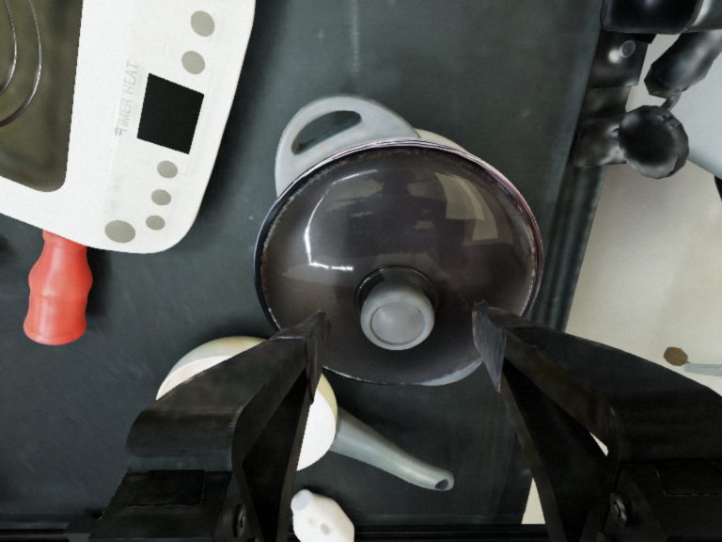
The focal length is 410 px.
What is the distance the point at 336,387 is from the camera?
294mm

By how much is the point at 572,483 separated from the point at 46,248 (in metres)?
0.252

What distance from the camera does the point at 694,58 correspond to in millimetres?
152

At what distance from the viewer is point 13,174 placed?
181 millimetres

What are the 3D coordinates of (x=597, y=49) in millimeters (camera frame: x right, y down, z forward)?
(103, -96, 179)

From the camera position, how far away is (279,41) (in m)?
0.181

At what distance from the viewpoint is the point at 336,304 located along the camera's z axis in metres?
0.163

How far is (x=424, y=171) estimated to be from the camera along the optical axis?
0.139 metres

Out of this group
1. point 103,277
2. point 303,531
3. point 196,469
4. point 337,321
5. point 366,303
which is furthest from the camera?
point 303,531

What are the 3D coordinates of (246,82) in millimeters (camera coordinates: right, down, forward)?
(-53, -87, 190)

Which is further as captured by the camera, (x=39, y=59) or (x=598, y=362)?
(x=39, y=59)

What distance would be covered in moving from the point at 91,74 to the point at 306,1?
0.298 feet

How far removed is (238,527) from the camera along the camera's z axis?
72mm

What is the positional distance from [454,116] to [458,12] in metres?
0.042

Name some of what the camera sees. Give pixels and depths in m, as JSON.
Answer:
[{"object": "pan", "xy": [335, 437], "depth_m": 0.278}]

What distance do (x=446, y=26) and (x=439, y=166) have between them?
79mm

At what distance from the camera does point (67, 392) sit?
0.305m

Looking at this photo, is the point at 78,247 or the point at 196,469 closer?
the point at 196,469
